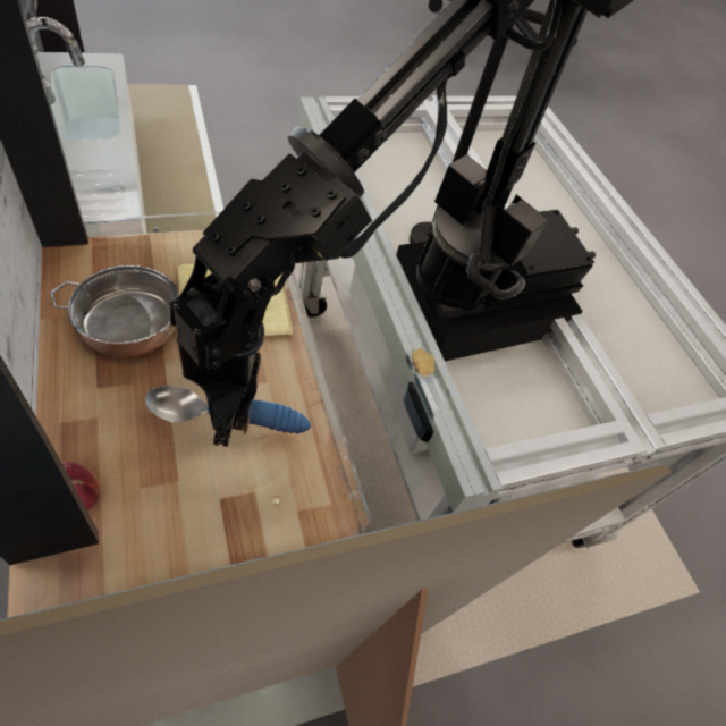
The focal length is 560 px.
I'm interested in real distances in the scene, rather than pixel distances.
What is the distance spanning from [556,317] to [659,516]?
2.236ft

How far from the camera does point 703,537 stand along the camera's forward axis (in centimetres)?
111.1

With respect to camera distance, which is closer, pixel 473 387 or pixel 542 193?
pixel 473 387

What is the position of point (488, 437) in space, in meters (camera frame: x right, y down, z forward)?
(0.135, 0.080, 0.607)

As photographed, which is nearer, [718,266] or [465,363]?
[465,363]

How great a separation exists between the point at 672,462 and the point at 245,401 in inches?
25.56

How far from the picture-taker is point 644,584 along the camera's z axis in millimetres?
1032

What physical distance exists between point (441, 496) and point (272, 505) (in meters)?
0.440

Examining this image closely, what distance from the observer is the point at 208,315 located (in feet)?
1.071

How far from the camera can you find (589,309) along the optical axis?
2.467ft

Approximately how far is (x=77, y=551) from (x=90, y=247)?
1.074ft

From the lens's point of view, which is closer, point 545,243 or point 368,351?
point 545,243

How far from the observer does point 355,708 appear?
0.765 m

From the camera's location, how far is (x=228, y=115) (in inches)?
65.62

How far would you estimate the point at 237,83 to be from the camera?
1.774m

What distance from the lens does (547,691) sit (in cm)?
90.0

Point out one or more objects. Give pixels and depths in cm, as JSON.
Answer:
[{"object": "spoon", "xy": [167, 406], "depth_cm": 45.3}, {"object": "silver metal pot", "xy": [132, 307], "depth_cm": 56.3}, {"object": "open drawer", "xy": [211, 175], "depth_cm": 82.2}]

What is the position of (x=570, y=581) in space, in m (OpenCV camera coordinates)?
(0.372, 0.392, 1.012)
